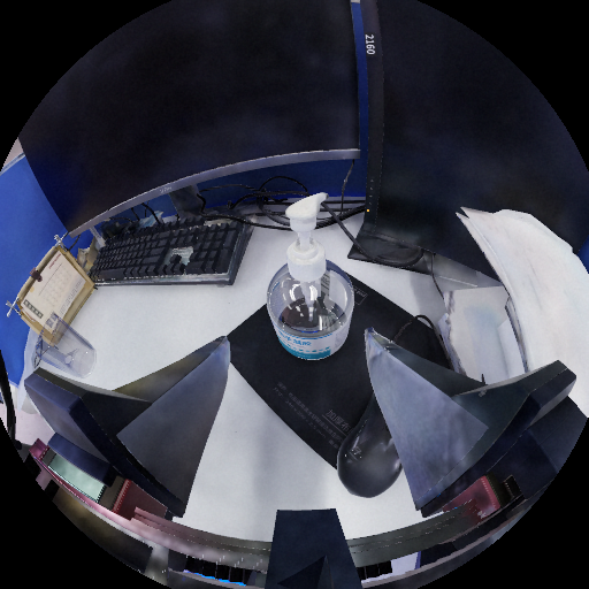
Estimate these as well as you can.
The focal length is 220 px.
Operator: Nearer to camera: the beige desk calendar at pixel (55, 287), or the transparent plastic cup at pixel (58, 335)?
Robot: The transparent plastic cup
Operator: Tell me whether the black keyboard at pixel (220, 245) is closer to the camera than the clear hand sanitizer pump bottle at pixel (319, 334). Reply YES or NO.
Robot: NO
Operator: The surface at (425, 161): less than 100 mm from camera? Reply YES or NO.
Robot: NO
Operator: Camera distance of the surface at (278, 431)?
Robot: Roughly 198 mm
